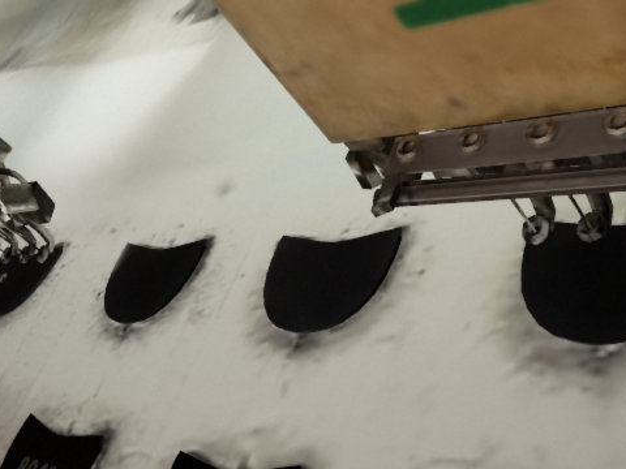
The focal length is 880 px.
Q1. What's nearer the camera in this picture, the surface at (531, 94) or the surface at (204, 133)?
A1. the surface at (531, 94)

Q2. Compute the depth of the surface at (184, 451) in camera coordinates. Use m. No need to be exact.
A2. ~0.29 metres

Q3. What's the straight distance from the surface at (184, 451) over to the surface at (342, 38), in m? No need to be exact.
A3. ~0.17 metres

Q4. which is nearer, the surface at (86, 305) or the surface at (342, 38)
A4. the surface at (342, 38)

Q5. How much farther from the camera is the surface at (200, 357) than the surface at (498, 59), in m? No need to be exact.
A5. ~0.16 metres

